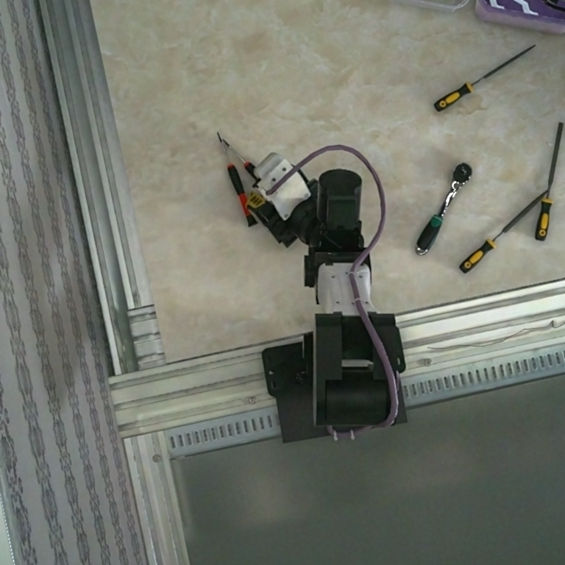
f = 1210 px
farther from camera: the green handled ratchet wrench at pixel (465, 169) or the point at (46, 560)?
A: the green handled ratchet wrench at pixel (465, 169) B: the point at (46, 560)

A

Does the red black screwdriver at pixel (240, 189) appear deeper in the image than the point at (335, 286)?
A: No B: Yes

B

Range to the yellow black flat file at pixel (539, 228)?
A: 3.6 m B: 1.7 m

B

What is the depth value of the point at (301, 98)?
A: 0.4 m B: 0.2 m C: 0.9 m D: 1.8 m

D

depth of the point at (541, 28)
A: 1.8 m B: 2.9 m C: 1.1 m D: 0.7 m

A

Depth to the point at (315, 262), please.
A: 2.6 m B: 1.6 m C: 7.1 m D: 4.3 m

B

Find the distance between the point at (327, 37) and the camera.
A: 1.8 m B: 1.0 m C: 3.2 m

A

